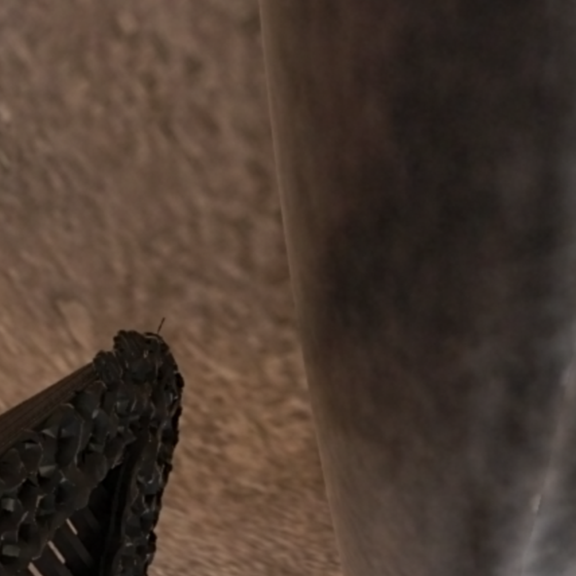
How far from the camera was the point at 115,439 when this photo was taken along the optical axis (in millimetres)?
88

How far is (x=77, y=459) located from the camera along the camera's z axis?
3.16 inches

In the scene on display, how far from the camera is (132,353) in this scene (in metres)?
0.094

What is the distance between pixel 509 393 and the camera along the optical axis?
49 mm

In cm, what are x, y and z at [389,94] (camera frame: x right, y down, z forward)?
(0.6, -1.2, 4.0)

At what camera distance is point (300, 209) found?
0.182 ft

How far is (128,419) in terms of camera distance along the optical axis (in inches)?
3.72

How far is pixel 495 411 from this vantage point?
0.051 m

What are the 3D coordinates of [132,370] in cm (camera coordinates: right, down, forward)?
(-2.3, 1.2, 9.3)

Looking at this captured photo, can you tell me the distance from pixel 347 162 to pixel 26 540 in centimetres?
5.4

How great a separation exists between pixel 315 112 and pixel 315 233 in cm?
1.1

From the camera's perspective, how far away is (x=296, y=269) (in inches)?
2.50

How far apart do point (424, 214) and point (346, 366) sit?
2.2 cm

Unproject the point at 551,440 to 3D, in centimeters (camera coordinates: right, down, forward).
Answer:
(2.2, 1.3, 5.1)

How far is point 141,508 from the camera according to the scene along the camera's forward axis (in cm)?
9.5

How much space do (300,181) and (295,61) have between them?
11 mm

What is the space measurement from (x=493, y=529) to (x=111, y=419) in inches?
2.01
